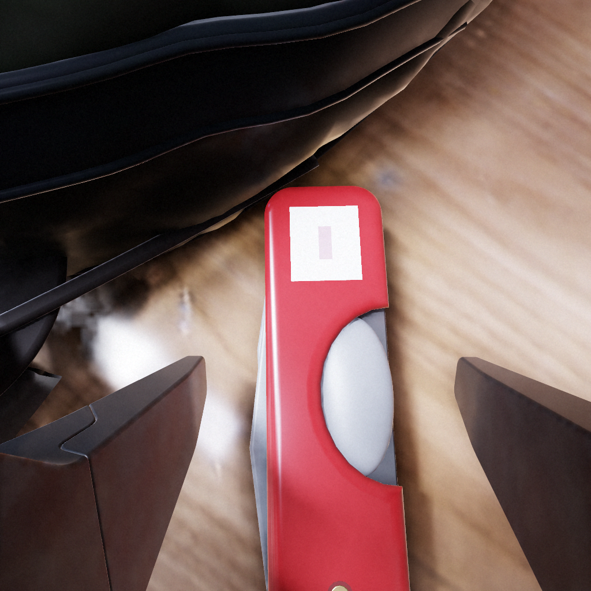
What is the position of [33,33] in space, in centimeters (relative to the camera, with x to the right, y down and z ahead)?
(-4.0, -4.0, 6.9)

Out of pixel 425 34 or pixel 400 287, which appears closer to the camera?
pixel 425 34

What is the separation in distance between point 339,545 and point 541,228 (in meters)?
0.109

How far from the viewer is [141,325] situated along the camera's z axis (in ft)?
0.435

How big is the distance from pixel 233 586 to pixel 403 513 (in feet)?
0.165

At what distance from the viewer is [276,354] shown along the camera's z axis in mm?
108

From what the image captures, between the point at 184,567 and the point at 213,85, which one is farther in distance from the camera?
the point at 184,567

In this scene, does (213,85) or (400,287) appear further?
(400,287)

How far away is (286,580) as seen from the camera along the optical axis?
0.097m

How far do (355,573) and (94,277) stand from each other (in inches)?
3.66

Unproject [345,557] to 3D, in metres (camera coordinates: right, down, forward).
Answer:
(0.011, 0.057, 0.098)

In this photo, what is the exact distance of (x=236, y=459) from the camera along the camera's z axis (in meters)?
0.124

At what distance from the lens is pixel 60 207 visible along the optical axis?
0.101 metres

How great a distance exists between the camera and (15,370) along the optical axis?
0.104 m

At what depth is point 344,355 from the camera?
0.110m

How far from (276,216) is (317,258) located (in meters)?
0.015

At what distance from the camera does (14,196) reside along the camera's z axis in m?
0.084
